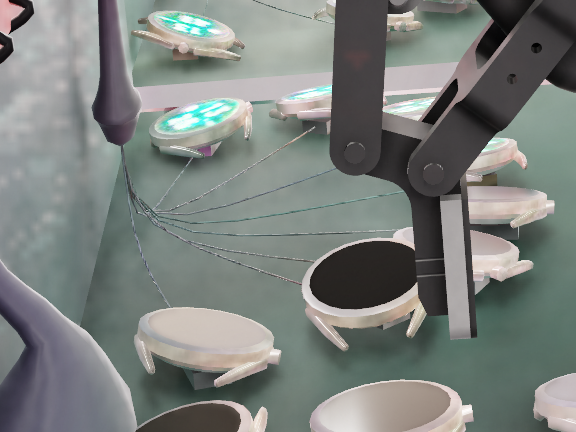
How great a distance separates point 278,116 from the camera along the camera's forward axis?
92.0 centimetres

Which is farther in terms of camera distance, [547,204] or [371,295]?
[547,204]

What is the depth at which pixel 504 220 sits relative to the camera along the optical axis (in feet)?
2.494

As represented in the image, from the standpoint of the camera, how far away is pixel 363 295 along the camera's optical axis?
26.78 inches

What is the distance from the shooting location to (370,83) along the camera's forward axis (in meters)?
0.461

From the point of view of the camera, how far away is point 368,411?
601 mm

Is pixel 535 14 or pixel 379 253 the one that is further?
pixel 379 253

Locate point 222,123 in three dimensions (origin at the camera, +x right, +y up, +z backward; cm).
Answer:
(-2.9, 4.1, -89.0)

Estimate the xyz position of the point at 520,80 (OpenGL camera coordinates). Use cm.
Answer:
(5.3, 3.1, -45.4)

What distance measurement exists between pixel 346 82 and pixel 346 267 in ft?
0.787

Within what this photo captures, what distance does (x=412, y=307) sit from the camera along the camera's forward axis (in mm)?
676

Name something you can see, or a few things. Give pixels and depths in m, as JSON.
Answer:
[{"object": "watch", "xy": [224, 111], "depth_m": 0.904}]

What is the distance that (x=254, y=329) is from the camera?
2.227 ft

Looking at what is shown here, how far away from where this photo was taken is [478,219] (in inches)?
29.89

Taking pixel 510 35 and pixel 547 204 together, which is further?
pixel 547 204

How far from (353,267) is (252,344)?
2.10 inches

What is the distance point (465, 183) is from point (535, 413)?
149mm
